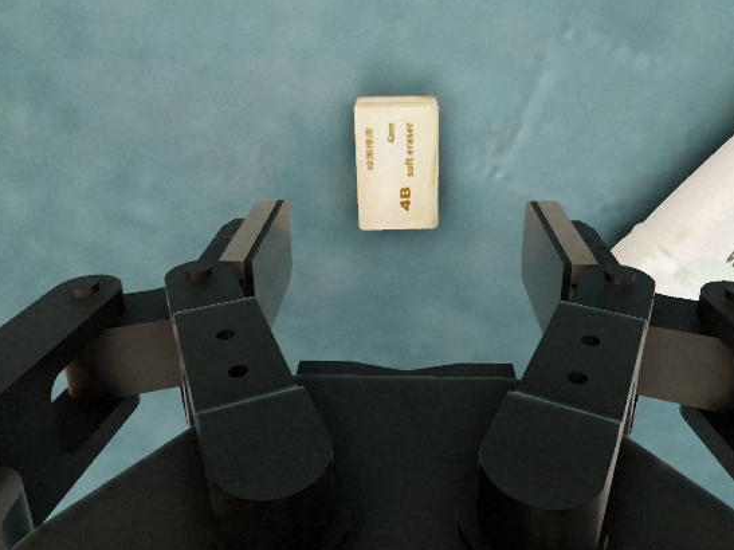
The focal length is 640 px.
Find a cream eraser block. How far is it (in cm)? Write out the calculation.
Position in the image: (403, 152)
Opposite edges: (396, 96), (396, 229)
Apparent size = 229 - 96 = 133 px
True size ~ 4.4 cm
Depth = focal length * true size / apparent size = 640 * 4.4 / 133 = 21.2 cm
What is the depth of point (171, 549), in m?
0.06
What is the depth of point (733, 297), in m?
0.10
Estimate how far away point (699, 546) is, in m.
0.06
